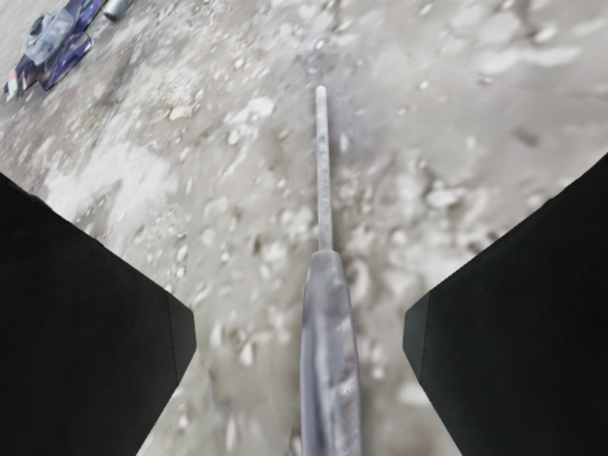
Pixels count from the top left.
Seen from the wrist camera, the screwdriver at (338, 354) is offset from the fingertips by 1.7cm to the right.
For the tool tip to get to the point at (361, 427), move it 2.6cm to the right, 7.5cm down and 3.4cm forward.
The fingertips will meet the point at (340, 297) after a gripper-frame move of 2.0cm to the right, 2.9cm down and 6.4cm forward.
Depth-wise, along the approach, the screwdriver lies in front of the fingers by 4.5cm.
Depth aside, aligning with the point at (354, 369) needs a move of 2.4cm to the right and 5.4cm down.
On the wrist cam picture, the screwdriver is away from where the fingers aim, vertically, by 4.7cm down.
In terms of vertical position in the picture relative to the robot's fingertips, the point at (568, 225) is further up.
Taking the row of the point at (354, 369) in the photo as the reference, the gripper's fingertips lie above it.
